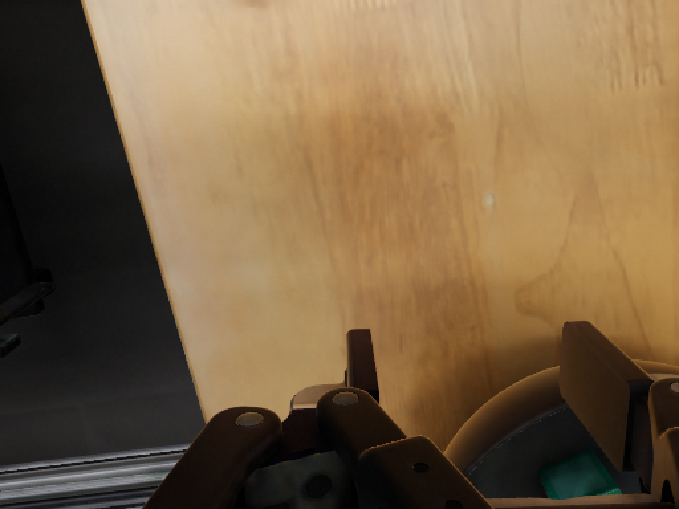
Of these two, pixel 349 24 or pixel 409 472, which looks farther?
pixel 349 24

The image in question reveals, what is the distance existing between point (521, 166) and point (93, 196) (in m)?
0.890

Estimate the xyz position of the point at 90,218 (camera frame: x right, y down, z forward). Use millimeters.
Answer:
(-420, -62, 1005)

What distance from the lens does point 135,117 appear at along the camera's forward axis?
0.801 feet

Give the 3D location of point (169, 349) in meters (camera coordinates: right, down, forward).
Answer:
(-0.308, 0.172, 1.077)

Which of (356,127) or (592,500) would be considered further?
(356,127)

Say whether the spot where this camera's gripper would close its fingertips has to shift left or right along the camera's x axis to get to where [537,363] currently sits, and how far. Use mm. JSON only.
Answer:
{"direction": "right", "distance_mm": 59}

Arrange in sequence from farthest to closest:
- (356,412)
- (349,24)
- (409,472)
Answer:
(349,24) > (356,412) > (409,472)

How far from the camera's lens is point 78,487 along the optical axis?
1091mm

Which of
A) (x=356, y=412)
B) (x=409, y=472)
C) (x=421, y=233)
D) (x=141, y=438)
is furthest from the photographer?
(x=141, y=438)

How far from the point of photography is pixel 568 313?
10.74 inches

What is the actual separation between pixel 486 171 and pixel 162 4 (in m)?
0.147

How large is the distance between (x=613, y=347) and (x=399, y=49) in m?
0.149

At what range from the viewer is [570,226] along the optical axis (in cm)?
26.1

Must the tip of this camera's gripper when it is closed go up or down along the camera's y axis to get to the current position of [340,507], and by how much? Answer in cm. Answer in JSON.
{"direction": "down", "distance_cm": 2.2}

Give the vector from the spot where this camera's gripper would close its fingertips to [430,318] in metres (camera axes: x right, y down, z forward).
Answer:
(0.007, 0.002, 0.106)

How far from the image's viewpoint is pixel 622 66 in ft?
0.793

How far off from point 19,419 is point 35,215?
400mm

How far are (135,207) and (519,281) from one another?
0.851 m

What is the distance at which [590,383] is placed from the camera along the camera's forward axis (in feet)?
0.472

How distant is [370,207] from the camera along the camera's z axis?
25.7 cm

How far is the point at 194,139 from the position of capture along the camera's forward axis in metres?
0.247

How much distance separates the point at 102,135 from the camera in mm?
966

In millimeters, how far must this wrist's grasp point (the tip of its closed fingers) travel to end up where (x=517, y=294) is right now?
114

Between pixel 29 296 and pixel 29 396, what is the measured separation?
0.775 m

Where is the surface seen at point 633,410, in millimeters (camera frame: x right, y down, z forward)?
(62, 33, 125)

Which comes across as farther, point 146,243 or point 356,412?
point 146,243
